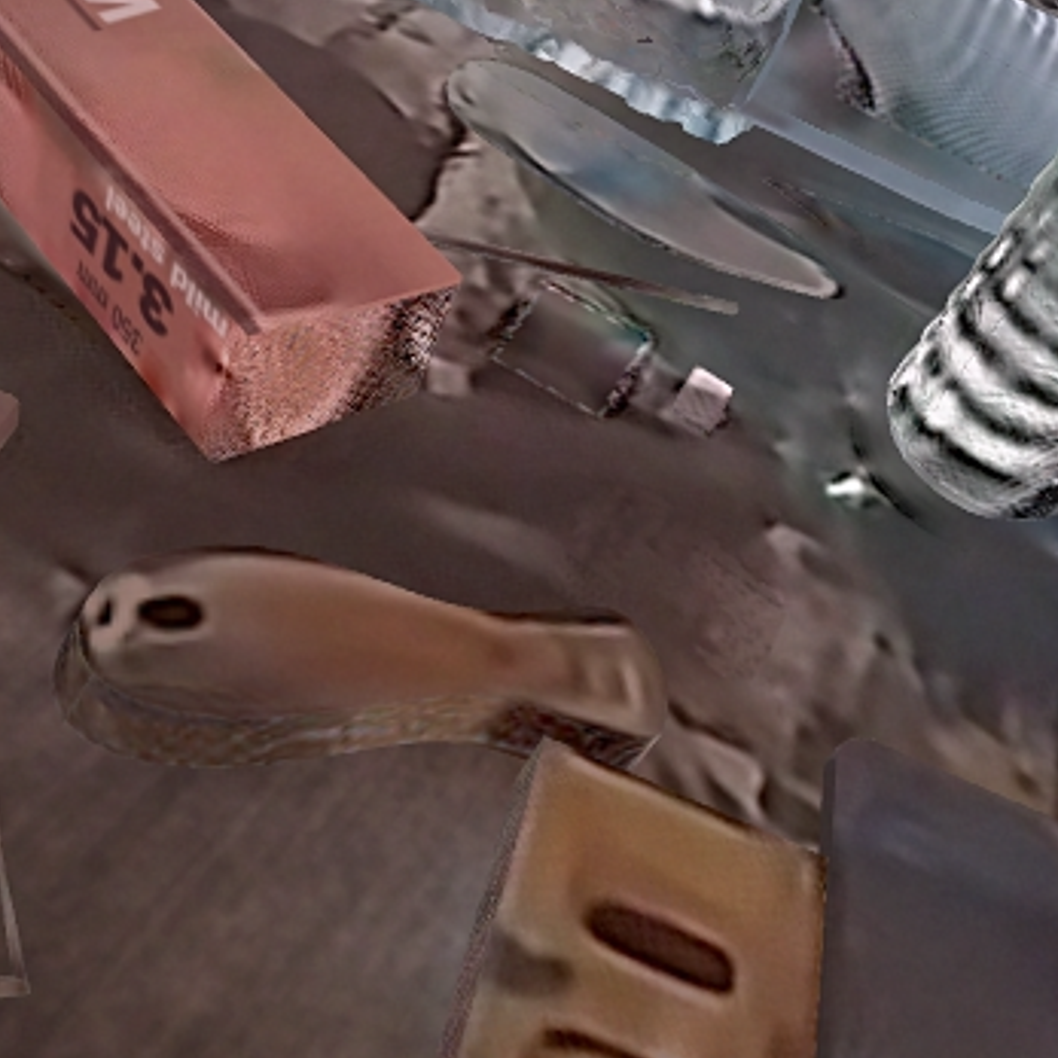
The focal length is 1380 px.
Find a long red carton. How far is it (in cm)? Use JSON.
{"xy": [163, 199], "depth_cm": 30.3}
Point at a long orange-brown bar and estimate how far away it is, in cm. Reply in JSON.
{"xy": [705, 961], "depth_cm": 24.1}
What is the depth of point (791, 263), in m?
0.449
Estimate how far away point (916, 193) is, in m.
0.528
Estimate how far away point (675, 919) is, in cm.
24.5
